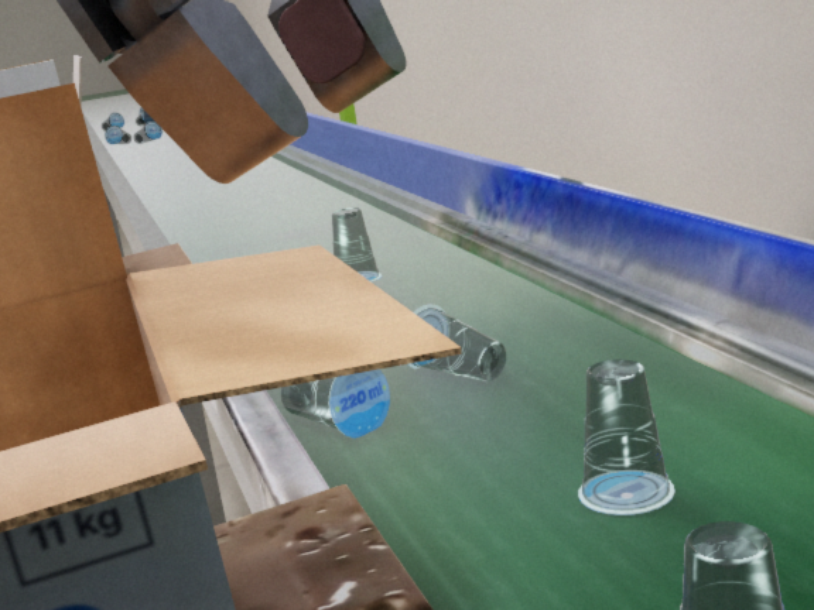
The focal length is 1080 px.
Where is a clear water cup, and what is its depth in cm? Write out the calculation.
Location: (646, 487)
Endpoints: (594, 364), (631, 513)
Size in the image = √((631 - 594)² + (513 - 364)²) = 154 px
Real size ≈ 9.8 cm
Depth = focal length × real size / size in the image = 1080 × 9.8 / 154 = 68.7 cm
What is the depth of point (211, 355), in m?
0.41
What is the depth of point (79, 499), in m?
0.26
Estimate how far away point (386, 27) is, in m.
0.42
